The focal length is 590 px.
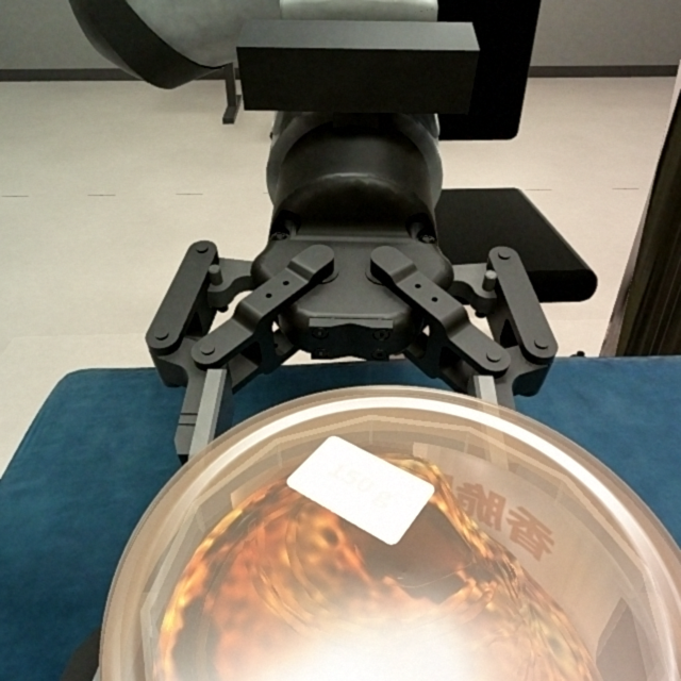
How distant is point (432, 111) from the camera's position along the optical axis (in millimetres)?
234

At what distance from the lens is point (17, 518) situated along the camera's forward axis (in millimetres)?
286

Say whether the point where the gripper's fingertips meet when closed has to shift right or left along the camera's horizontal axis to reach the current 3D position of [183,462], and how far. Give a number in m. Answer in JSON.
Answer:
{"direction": "left", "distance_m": 0.060}

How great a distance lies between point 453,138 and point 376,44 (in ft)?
3.73

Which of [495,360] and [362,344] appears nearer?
[495,360]

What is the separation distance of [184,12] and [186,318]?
0.531 ft

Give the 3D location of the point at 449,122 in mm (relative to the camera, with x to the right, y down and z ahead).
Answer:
(234, -468, 1258)

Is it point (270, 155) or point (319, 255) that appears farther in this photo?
point (270, 155)

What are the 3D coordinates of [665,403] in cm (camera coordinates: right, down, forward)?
(19.9, 3.9, 35.9)

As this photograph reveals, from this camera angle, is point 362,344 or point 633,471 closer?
point 362,344

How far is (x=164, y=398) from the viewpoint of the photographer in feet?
1.18

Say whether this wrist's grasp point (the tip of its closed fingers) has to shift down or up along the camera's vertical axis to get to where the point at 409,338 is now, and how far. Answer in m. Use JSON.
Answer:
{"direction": "up", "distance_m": 0.052}

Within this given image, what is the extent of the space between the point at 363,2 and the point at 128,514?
0.25m

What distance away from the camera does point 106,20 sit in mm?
281

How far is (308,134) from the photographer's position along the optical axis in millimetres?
265

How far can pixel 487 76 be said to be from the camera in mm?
1208

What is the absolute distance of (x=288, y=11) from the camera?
232 millimetres

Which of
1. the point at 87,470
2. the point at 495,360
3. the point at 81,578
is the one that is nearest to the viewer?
the point at 495,360

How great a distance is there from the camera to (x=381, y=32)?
0.23 meters

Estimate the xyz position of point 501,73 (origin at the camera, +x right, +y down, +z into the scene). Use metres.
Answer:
(0.333, -0.550, 1.208)

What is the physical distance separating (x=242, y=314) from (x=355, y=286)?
0.05 m

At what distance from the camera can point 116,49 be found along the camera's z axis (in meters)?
0.29

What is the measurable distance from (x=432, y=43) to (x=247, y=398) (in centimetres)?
22.4

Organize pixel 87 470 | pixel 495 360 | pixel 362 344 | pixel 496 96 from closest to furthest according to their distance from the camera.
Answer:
pixel 495 360
pixel 362 344
pixel 87 470
pixel 496 96

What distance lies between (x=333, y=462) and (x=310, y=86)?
0.17 metres

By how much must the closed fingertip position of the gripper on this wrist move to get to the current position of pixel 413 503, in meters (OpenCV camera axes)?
(0.002, -0.026, -0.017)

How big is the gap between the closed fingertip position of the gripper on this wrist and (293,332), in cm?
13.1
